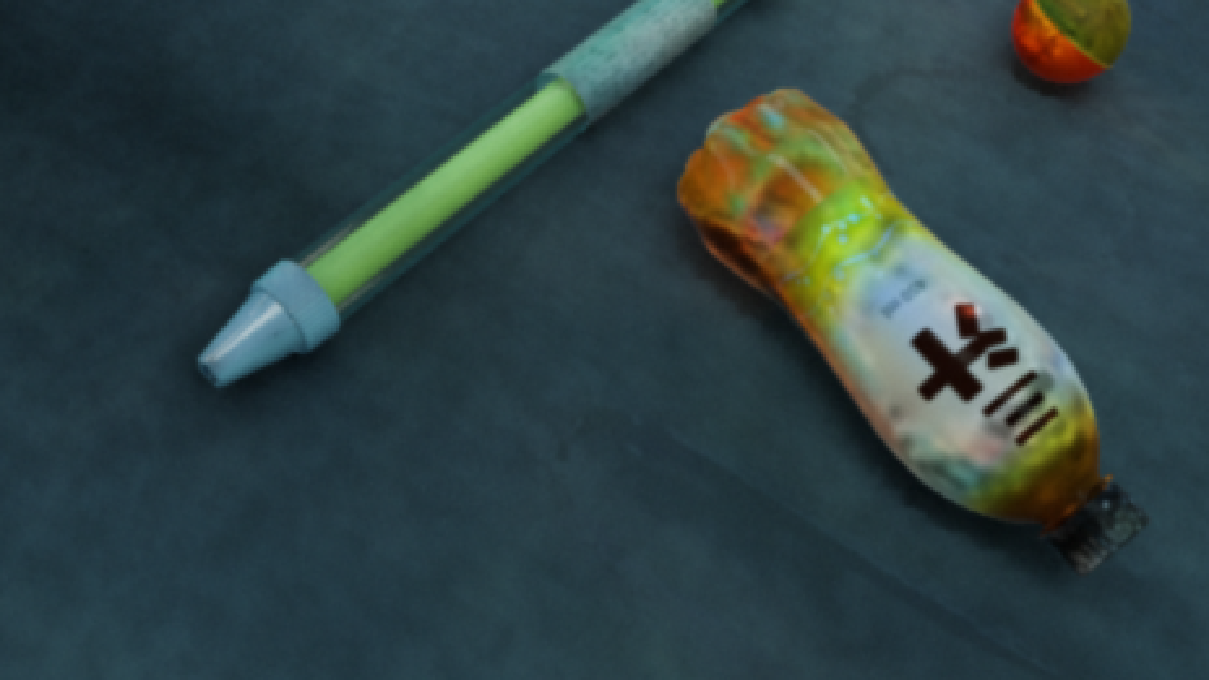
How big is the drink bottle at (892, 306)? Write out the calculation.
Physical size ≈ 18.0 cm
Edges: (720, 117), (1078, 511)
Size in pixels = √((1078 - 720)² + (511 - 117)²) = 532 px
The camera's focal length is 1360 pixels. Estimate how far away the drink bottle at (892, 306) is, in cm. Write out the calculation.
Depth = focal length × physical size / size in pixels = 1360 × 18.0 / 532 = 46.0 cm
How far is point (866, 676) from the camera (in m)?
0.44
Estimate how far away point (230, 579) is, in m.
0.43
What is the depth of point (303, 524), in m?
0.45
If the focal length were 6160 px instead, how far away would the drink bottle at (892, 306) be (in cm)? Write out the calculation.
Depth = focal length × physical size / size in pixels = 6160 × 18.0 / 532 = 208.4 cm
